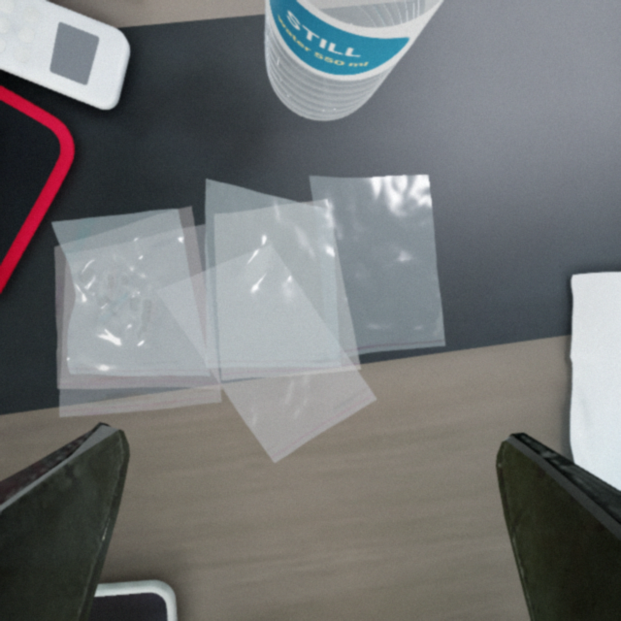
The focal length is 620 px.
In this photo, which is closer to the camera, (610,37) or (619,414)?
(610,37)

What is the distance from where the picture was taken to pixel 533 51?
35.4cm

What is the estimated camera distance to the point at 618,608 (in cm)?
8.8

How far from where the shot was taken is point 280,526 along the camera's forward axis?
0.373 metres

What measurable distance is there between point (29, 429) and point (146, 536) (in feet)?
0.298

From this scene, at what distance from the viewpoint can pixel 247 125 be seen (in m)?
0.343

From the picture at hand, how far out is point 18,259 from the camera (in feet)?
1.103

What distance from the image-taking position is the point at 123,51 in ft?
1.044

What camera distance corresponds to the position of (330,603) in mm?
383

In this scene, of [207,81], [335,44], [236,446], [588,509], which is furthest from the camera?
[236,446]

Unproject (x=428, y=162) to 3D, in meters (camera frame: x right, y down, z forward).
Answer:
(0.067, -0.084, 0.355)

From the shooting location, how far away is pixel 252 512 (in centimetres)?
37.1

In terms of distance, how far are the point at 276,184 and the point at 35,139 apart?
0.422 feet

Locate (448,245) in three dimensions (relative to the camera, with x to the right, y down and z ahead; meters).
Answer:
(0.080, -0.038, 0.363)

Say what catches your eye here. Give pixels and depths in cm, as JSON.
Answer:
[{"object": "empty clear zip bag", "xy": [184, 395], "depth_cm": 35.6}]

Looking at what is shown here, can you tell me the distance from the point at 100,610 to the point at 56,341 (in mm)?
157

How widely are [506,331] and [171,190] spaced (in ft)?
0.690

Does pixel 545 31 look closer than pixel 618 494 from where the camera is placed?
No
